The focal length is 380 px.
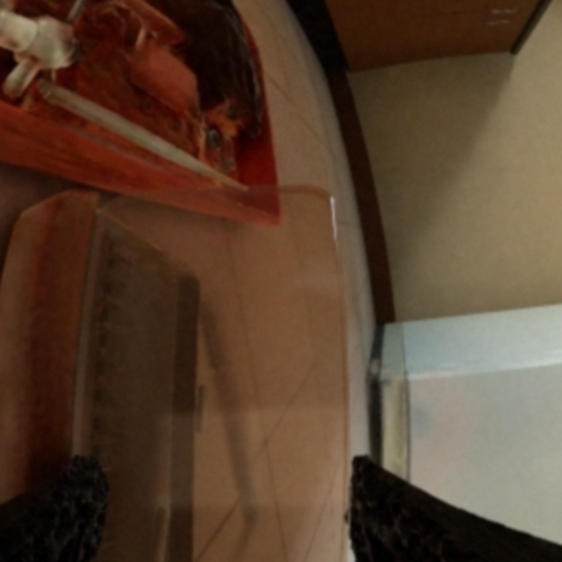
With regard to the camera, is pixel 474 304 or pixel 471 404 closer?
pixel 471 404

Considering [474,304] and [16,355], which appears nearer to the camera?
[16,355]

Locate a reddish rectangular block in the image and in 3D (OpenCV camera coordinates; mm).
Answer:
(171,85), at (-47, -92, 157)

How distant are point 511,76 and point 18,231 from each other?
192.6 centimetres

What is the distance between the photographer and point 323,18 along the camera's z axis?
1.117m

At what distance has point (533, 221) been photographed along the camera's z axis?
143.5cm

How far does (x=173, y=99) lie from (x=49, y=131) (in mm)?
93

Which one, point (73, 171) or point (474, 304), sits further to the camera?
point (474, 304)

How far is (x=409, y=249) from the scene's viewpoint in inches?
63.52

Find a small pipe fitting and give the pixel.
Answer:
(6, 28)

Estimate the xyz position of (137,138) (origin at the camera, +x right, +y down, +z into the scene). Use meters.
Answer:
(-0.055, -0.058, 0.138)

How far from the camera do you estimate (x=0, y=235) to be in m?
0.104

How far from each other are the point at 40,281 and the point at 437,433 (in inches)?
44.17

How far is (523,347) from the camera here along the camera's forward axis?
101.5cm

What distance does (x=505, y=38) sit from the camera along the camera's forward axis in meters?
1.206

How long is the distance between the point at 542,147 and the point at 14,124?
1876mm

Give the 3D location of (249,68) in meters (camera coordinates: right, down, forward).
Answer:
(-0.017, -0.150, 0.242)

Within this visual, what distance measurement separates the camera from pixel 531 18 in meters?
1.010

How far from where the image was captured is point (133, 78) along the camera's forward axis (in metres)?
0.146
